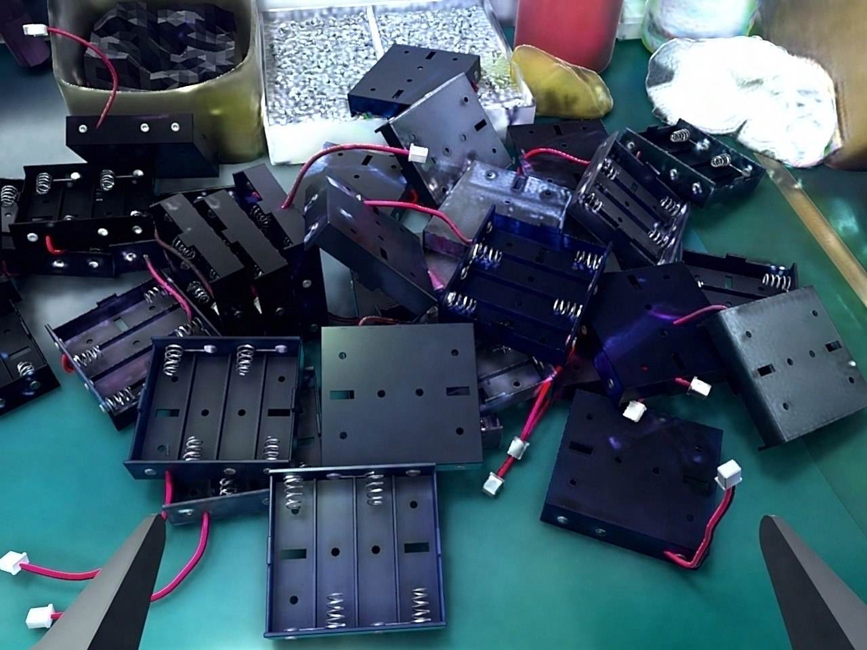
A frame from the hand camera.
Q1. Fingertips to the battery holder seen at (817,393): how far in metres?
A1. 0.231 m

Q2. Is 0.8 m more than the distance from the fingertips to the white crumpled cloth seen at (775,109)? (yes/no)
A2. Yes

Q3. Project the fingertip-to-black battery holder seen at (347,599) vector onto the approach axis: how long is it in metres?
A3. 0.066 m

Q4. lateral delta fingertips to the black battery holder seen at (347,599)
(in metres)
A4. Left 0.036 m

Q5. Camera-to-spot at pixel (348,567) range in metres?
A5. 0.278 m

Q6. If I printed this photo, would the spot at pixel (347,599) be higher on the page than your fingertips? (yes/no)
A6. No

